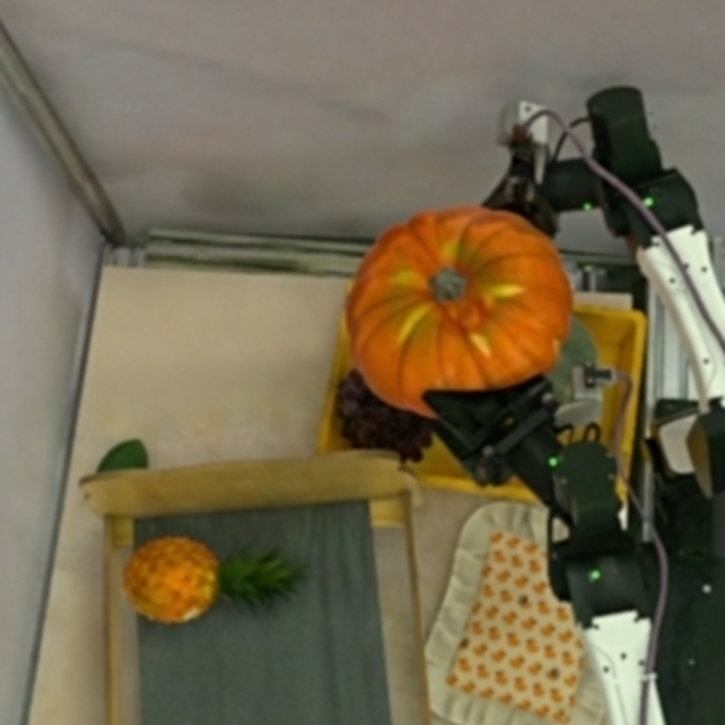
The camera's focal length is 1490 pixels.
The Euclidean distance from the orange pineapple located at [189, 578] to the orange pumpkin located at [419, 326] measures 0.43 metres.
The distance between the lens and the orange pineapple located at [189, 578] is 1.70 metres.
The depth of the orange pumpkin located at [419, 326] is 1.50 metres.
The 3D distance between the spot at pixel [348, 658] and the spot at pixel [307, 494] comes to 0.19 metres.
